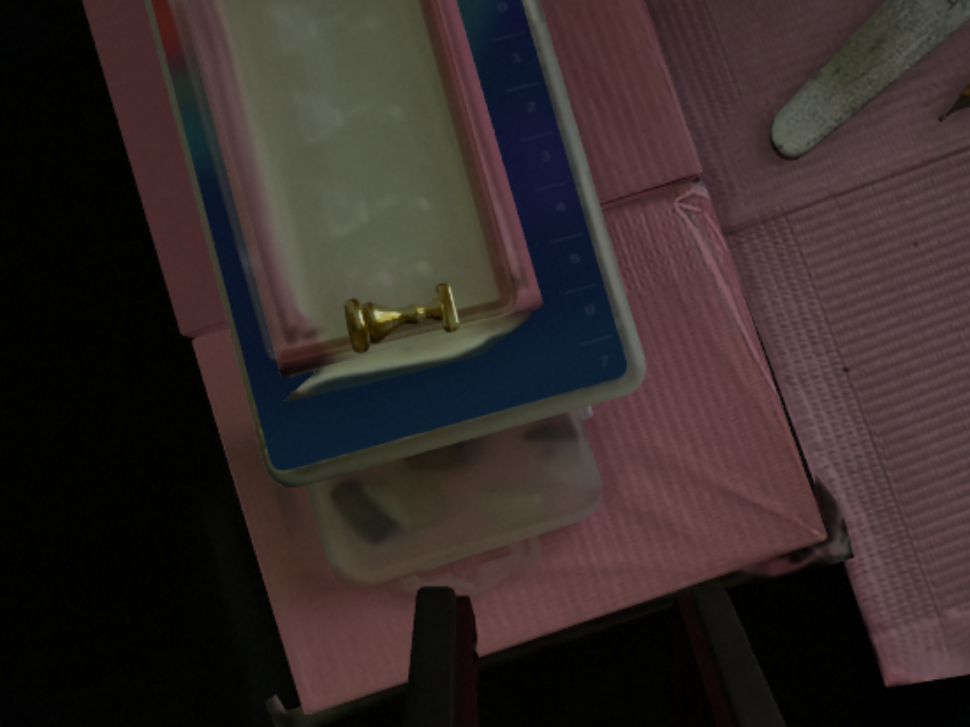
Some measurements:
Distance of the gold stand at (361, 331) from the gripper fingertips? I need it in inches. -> 3.8 inches.
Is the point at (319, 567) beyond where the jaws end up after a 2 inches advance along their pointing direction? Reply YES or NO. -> YES.
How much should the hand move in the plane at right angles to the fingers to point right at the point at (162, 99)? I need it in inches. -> Left: 4.2 inches / up: 1.7 inches.
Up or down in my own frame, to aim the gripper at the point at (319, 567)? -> Down.
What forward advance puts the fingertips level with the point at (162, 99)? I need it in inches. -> 7.3 inches.
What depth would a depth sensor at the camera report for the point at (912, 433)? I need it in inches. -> 12.1 inches.
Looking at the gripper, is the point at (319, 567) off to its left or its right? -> Left.
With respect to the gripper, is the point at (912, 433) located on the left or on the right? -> Right.
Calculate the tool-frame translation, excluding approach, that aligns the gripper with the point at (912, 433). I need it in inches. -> Right: 5.2 inches / down: 2.3 inches.
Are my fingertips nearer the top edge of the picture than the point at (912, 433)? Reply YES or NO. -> NO.
